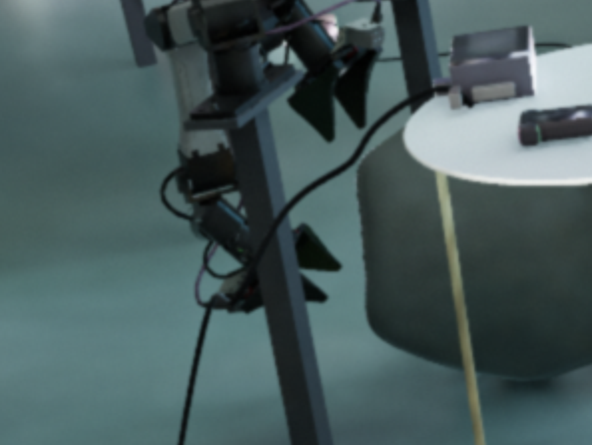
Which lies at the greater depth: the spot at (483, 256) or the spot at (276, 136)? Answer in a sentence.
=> Comparing how far the spot at (483, 256) and the spot at (276, 136) are from the camera, the farther is the spot at (276, 136).
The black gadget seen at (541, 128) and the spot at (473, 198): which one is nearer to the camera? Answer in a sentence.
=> Between the black gadget seen at (541, 128) and the spot at (473, 198), the one that comes first in depth is the black gadget seen at (541, 128).
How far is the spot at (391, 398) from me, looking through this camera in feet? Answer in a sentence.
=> In this image, the depth of the spot at (391, 398) is roughly 15.2 feet.
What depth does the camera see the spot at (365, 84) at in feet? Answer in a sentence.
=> The spot at (365, 84) is at a depth of 14.7 feet.
